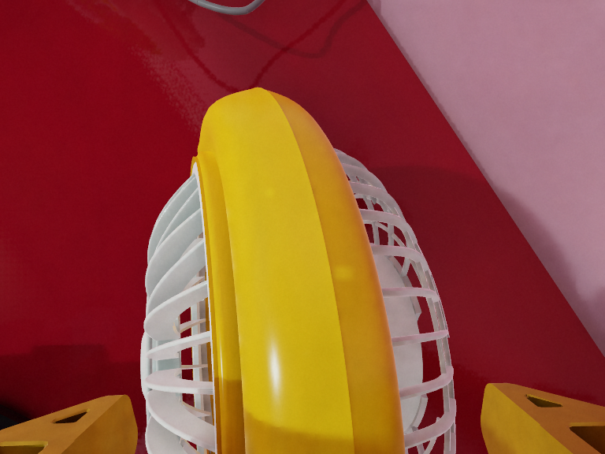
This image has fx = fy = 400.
the depth at the yellow fan at 347,344 in cm? Roughly is fine. Spell it out.
Answer:
Eight centimetres.
What's farther from the viewpoint: point 504,150 or point 374,216?
Answer:
Point 504,150.
what depth is point 342,282 at
I need it in cm. Roughly is fine. Spell it out.
Answer:
Nine centimetres.
For this image, determine the depth of point 487,353. I need it in cm. Roughly is fine. Spell it out.
Answer:
Thirty-seven centimetres.
distance point 504,150 and the yellow fan at 347,344
I need it in cm. Roughly is fine. Spell it out.
Answer:
Thirty-four centimetres.
What's the distance to point 338,358 from the camera position in cm? Roughly is fine. Spell it out.
Answer:
Eight centimetres.
